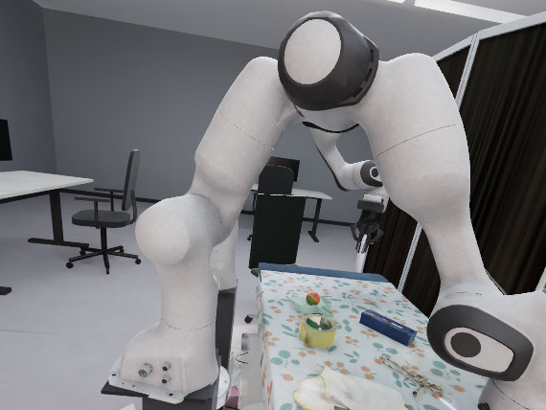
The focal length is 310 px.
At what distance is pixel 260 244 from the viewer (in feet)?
6.993

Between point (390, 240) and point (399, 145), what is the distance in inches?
53.68

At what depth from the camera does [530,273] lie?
98.0 cm

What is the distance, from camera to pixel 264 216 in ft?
6.931

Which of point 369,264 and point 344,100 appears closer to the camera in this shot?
point 344,100

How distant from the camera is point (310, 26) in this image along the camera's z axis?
0.392 meters

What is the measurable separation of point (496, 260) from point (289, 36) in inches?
43.02

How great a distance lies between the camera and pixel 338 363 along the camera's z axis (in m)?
0.724

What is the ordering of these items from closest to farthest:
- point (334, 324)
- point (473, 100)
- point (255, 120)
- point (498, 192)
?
point (255, 120) < point (334, 324) < point (498, 192) < point (473, 100)

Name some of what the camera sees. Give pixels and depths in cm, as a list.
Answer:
- white cloth (348, 393): 59.3 cm
- yellow tape roll (319, 334): 77.5 cm
- black upright panel (282, 223): 221.2 cm

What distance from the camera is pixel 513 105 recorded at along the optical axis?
1.122 m

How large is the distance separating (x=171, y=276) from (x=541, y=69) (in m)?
1.267

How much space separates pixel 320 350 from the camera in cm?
77.3

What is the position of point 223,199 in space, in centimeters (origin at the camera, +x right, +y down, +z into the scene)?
(-9.0, -0.1, 57.2)

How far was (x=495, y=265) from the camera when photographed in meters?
1.075

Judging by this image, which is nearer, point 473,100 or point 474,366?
point 474,366

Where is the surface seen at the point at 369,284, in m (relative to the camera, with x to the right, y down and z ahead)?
(0.423, 0.362, 1.324)

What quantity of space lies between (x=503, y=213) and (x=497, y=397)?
3.000ft
